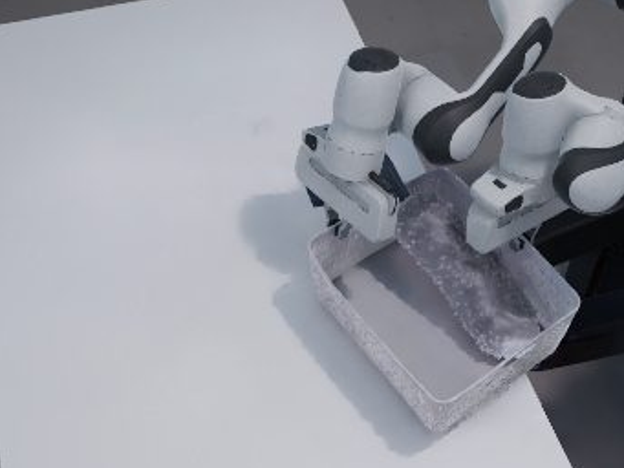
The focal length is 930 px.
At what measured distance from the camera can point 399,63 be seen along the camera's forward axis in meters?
1.272

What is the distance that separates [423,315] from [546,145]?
0.369m

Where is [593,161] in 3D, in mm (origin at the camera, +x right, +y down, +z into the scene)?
(351, -90, 1138)

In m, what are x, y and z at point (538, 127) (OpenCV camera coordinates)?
(0.299, -0.142, 1.214)

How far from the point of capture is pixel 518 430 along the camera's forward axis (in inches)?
53.54

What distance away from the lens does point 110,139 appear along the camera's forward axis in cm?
174.8

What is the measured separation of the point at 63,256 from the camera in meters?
1.585

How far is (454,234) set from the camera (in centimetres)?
139.8

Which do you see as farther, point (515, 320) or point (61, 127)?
point (61, 127)

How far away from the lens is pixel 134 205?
5.412ft

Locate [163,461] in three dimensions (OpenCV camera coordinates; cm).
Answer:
(-21.0, 32.5, 135.3)

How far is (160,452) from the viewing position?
1.362 metres

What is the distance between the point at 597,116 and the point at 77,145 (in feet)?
3.146

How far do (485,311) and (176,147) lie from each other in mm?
678

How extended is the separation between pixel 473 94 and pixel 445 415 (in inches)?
17.59

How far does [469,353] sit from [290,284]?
1.041 feet

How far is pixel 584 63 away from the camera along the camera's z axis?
2.967 meters

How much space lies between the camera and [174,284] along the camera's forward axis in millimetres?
1544

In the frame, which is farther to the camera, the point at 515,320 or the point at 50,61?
the point at 50,61

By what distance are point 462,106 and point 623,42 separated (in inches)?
78.70
